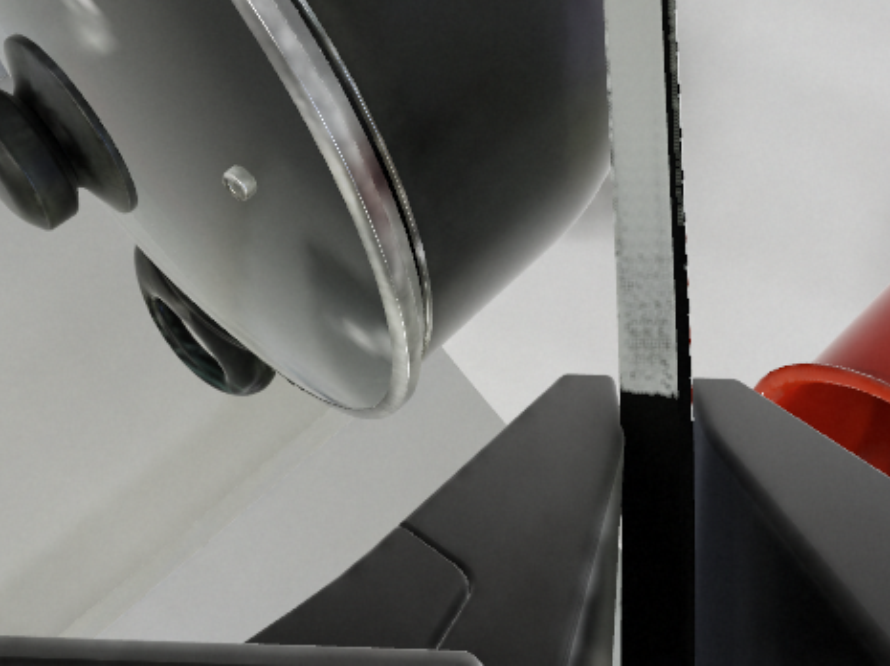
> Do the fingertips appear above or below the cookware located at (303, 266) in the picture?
below
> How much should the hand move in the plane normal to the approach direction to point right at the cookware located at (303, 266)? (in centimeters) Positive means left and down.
(7.0, 7.8)
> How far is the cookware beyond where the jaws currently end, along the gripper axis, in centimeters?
23.5
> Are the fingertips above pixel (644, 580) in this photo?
yes
